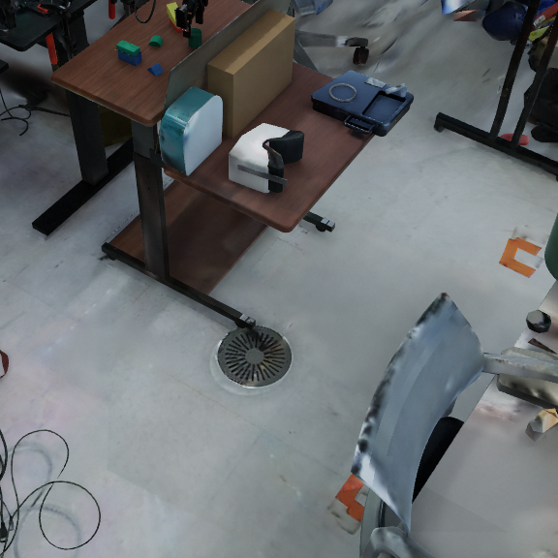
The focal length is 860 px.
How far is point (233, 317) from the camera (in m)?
2.673
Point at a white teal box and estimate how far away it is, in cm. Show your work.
Position in the image: (197, 118)
Edges: (161, 158), (221, 98)
Span in pixels = sqrt((221 - 161)**2 + (158 - 98)**2) = 85 px
Actual span ~ 22.4 cm
Distance = focal length * actual span / span in pixels = 860 * 22.4 / 85 = 226.6 cm
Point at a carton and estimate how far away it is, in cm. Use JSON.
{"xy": [250, 77], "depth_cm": 229.4}
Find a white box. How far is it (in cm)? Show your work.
Position in the image: (263, 159)
Edges: (257, 190), (272, 125)
Span in pixels = sqrt((272 - 257)**2 + (190 - 125)**2) = 67 px
Actual span ~ 18.3 cm
Distance = focal length * actual span / span in pixels = 860 * 18.3 / 67 = 234.9 cm
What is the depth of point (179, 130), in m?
2.160
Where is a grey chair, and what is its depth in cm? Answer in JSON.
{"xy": [444, 339], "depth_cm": 177.2}
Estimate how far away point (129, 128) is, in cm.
323.3
